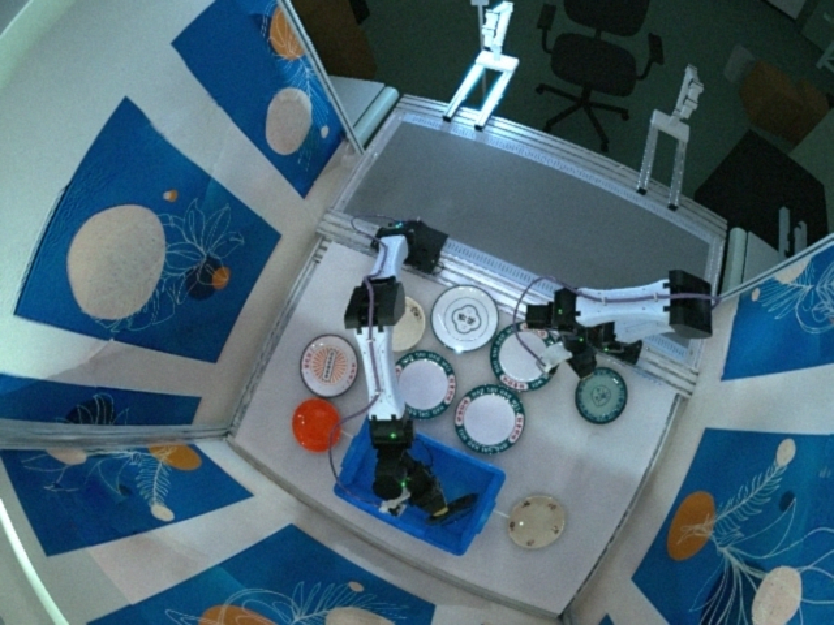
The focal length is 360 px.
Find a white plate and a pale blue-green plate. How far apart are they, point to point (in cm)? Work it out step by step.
White plate: pixel (469, 322), depth ≈ 94.8 cm
Pale blue-green plate: pixel (590, 393), depth ≈ 85.1 cm
Difference in the image plane ≈ 36.4 cm
Depth difference = 94.8 - 85.1 = 9.7 cm
Distance = √(difference in the image plane² + depth difference²) = √(36.4² + 9.7²) = 37.7 cm
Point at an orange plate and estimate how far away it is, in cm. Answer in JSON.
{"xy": [317, 427], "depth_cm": 95.2}
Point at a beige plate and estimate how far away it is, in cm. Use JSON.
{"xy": [533, 513], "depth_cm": 80.5}
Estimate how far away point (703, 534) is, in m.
0.469
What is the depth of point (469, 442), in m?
0.870
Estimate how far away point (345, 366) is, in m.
0.977
